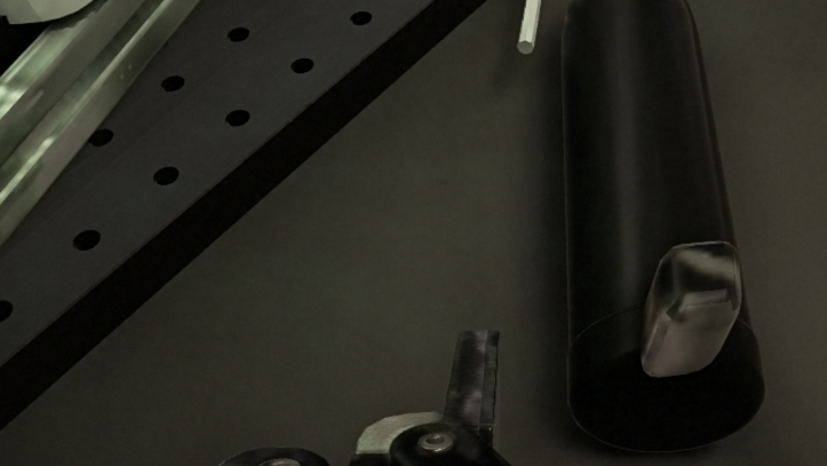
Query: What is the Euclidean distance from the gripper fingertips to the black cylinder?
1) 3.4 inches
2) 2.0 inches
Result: 2)
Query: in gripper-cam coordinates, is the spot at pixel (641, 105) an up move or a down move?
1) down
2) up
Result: 2)
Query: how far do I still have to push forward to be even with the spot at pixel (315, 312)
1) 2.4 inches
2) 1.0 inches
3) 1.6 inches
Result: 1)
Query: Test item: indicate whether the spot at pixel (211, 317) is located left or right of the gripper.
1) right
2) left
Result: 2)
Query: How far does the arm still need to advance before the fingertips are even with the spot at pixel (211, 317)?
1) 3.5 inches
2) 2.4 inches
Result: 2)
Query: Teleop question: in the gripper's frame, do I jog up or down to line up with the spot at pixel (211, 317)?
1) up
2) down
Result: 2)
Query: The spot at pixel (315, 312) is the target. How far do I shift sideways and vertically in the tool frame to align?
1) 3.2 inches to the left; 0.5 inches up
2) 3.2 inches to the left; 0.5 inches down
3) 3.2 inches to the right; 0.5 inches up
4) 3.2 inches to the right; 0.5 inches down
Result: 2)
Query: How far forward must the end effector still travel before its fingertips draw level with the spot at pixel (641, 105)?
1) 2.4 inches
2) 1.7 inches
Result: 1)
